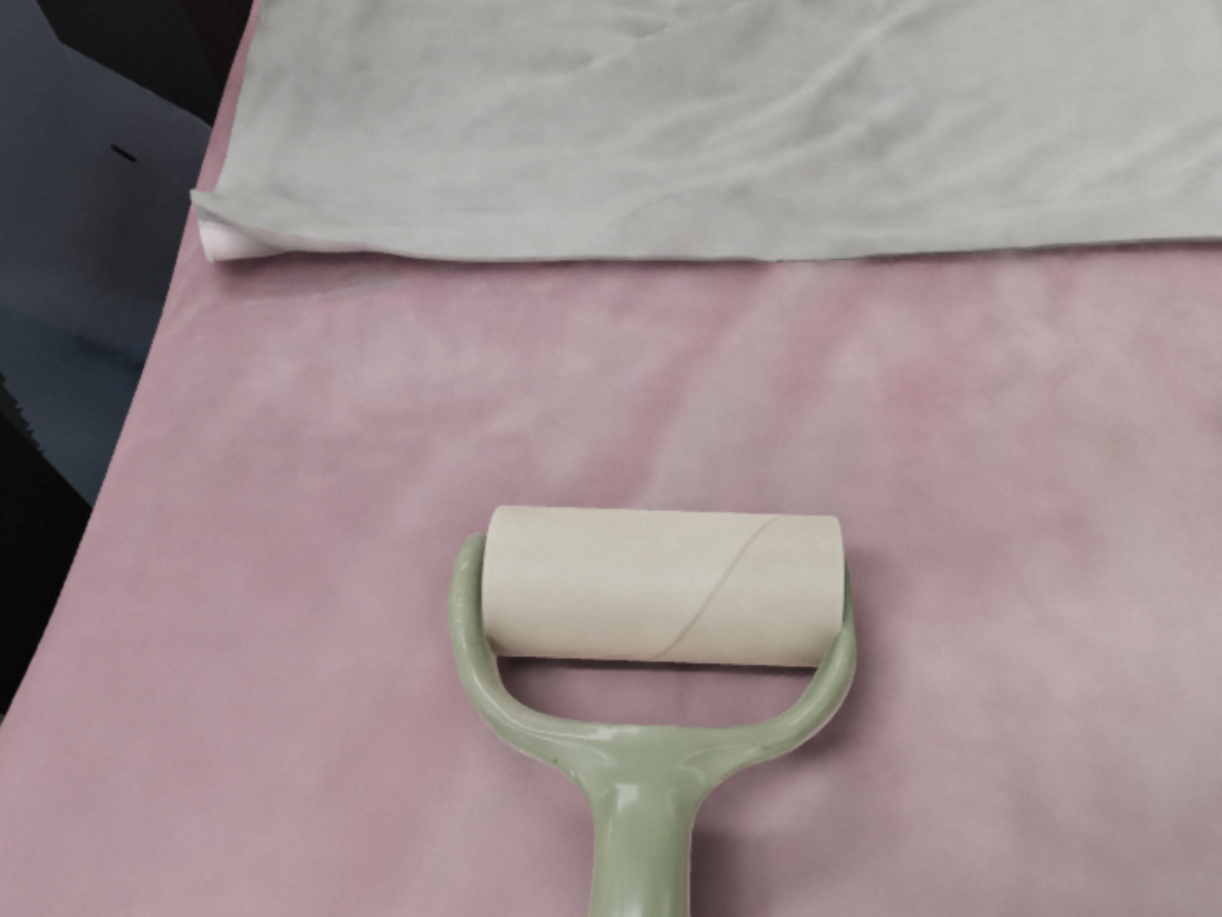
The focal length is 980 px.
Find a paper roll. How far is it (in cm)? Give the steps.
Position in the image: (771, 598)
Edges: (482, 580), (844, 592)
Apparent size = sqrt((844 - 482)^2 + (592 - 580)^2) = 362 px
Physical size: about 9.8 cm
Depth = focal length * physical size / apparent size = 980 * 9.8 / 362 = 26.5 cm
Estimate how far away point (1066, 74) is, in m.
0.439
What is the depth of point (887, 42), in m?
0.443
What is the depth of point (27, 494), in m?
0.561
